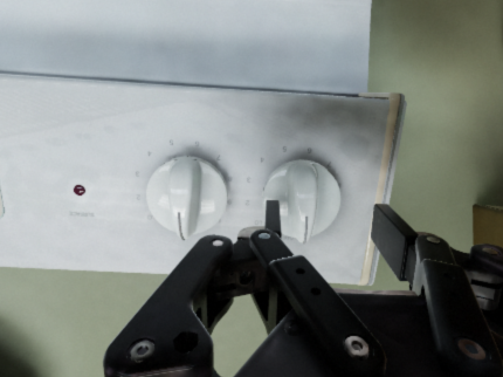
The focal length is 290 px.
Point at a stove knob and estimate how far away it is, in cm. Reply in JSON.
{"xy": [302, 219], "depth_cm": 16.5}
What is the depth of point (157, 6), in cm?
23.8
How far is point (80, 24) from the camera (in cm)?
23.5
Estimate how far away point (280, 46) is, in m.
0.238
